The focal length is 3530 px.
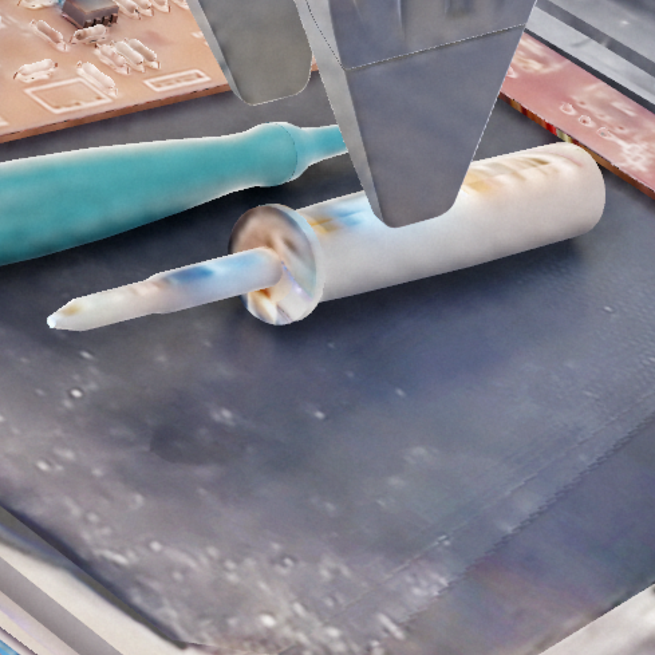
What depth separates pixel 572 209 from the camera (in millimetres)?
621

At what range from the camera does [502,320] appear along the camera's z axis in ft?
1.975

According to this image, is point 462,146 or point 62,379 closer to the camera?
point 462,146

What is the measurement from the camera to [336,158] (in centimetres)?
63.7

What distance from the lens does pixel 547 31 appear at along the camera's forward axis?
70.3 centimetres

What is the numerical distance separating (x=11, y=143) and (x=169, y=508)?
4.18 inches

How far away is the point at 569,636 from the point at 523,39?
204 millimetres

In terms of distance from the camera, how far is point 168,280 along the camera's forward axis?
0.556 m

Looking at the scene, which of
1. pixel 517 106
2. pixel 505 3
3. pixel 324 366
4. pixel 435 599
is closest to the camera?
pixel 505 3

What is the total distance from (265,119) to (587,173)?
61mm

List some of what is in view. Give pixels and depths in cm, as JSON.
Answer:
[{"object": "soldering iron", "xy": [272, 259], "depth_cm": 57.2}, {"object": "narrow red brown circuit board", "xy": [615, 119], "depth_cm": 67.7}]

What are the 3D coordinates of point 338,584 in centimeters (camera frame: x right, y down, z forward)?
(0.2, 3.8, 52.1)

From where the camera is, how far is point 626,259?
0.633 metres

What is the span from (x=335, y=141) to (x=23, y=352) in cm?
9.7

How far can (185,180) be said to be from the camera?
595 millimetres

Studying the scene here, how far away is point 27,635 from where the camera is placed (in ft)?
1.621

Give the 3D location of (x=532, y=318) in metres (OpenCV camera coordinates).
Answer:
(0.035, -0.002, 0.606)

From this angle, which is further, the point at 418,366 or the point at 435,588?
the point at 418,366
